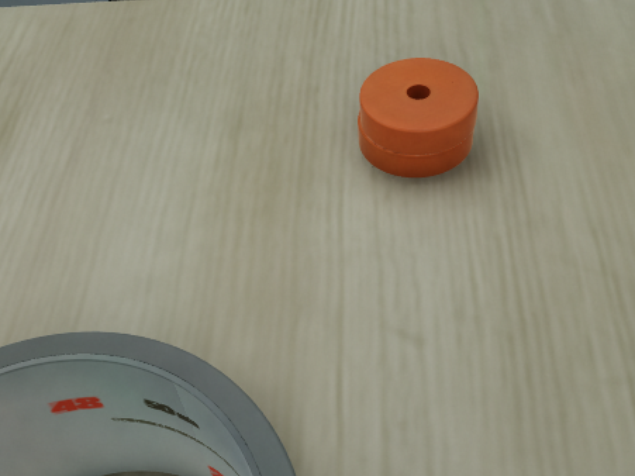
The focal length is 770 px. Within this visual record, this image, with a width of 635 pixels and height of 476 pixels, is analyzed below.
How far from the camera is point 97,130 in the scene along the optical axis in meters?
0.272

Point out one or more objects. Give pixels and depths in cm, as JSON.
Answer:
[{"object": "orange circle", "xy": [423, 102], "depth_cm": 23.5}]

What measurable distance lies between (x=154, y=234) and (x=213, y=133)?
4.8 centimetres

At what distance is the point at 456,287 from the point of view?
214mm

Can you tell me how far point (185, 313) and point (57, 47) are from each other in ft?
0.498

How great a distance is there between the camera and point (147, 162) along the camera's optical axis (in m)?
0.258

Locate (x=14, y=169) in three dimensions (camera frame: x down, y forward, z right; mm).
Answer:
(-23, 261, -103)

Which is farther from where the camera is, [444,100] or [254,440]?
[444,100]

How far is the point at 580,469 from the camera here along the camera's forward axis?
17.7 centimetres

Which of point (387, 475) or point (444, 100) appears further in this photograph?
point (444, 100)

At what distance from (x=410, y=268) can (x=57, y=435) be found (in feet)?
0.341

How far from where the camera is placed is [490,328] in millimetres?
204

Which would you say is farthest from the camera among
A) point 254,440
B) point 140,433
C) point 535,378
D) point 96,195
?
point 96,195

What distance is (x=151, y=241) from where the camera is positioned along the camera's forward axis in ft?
0.768

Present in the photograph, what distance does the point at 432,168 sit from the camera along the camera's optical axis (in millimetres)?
239

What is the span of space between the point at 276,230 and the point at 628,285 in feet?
0.326

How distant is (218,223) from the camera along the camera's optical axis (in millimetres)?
237

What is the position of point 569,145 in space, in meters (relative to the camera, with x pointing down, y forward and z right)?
(-0.029, 0.247, 0.080)
